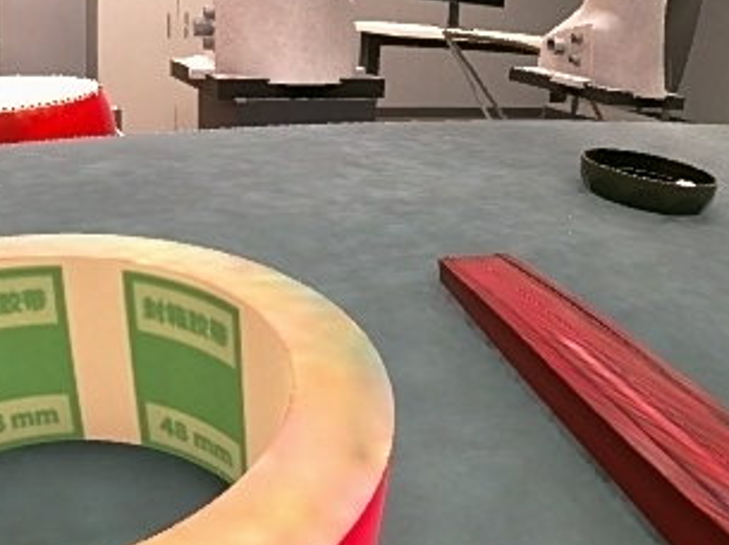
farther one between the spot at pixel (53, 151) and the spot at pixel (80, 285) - the spot at pixel (53, 151)
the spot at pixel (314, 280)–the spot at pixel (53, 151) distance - 0.229m
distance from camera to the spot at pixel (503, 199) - 0.336m
